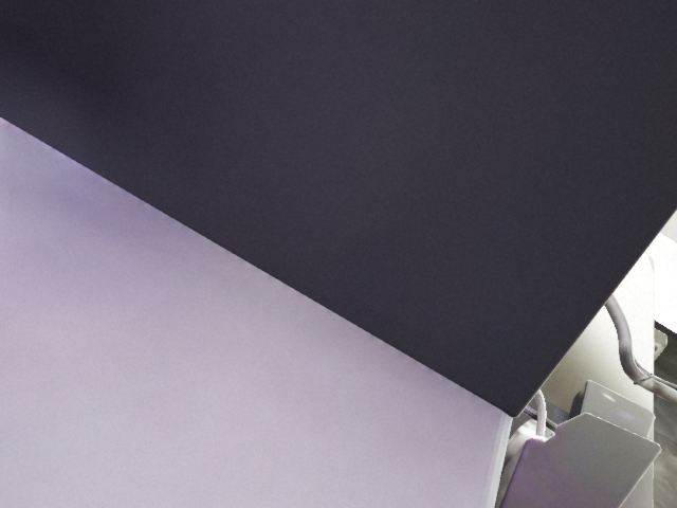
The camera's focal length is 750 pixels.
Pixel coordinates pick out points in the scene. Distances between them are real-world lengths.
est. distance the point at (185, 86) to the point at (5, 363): 13.6 cm.
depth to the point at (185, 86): 31.4 cm.
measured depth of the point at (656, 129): 26.0 cm.
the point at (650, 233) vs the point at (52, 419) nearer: The point at (52, 419).
